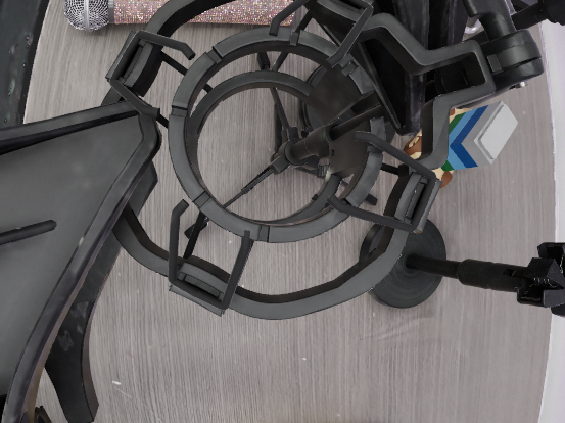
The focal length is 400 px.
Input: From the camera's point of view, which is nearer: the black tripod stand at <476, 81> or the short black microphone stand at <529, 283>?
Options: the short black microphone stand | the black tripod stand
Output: the black tripod stand
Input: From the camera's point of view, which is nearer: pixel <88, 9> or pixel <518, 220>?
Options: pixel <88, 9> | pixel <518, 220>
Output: pixel <88, 9>
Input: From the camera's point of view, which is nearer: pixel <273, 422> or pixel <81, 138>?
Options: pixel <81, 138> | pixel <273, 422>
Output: pixel <81, 138>
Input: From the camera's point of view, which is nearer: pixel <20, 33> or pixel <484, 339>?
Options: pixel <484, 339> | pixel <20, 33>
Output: pixel <20, 33>
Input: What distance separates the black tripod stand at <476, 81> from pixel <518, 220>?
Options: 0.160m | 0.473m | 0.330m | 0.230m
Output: 0.473m
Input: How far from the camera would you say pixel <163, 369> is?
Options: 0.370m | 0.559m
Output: 0.370m
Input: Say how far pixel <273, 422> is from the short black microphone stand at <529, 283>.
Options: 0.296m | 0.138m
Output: 0.296m
